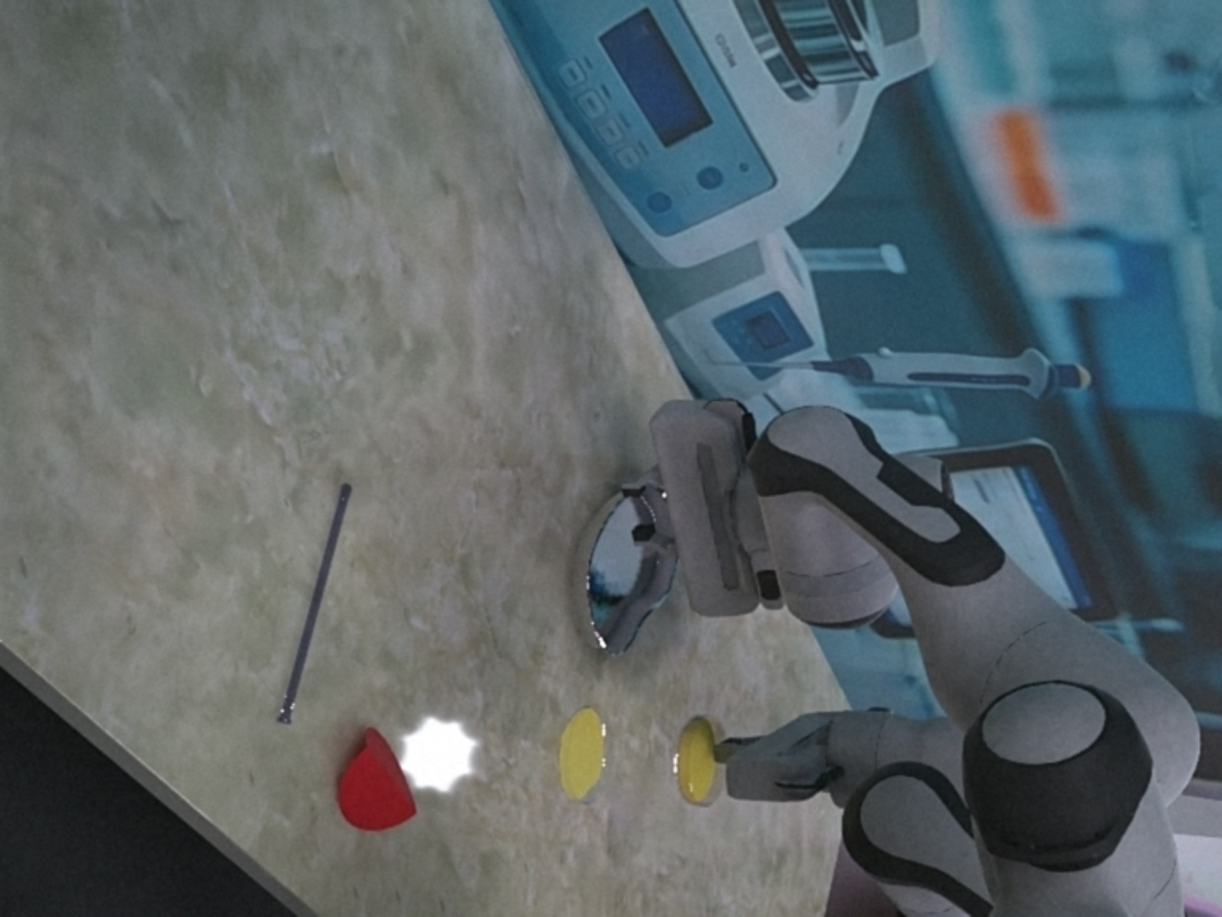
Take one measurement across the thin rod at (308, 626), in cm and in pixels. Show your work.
Physical size ≈ 17.4 cm
Edge pixels: (283, 724), (346, 482)
Size in pixels = sqrt((346 - 283)^2 + (724 - 482)^2) = 250 px
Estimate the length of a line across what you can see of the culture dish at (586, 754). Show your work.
Physical size ≈ 9.2 cm
Edge pixels: (586, 705), (586, 805)
Size in pixels = 805 - 705 = 100 px
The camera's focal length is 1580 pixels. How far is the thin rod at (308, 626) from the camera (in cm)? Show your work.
Depth = focal length * physical size / size in pixels = 1580 * 17.4 / 250 = 110.0 cm
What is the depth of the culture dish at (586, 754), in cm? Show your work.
Depth = focal length * physical size / size in pixels = 1580 * 9.2 / 100 = 145.4 cm
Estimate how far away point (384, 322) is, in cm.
116.4
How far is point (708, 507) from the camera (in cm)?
138.6
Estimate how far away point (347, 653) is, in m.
1.119
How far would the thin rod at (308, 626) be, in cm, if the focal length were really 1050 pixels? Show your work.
Depth = focal length * physical size / size in pixels = 1050 * 17.4 / 250 = 73.1 cm
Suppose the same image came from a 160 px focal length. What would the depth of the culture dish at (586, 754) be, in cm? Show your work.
Depth = focal length * physical size / size in pixels = 160 * 9.2 / 100 = 14.7 cm
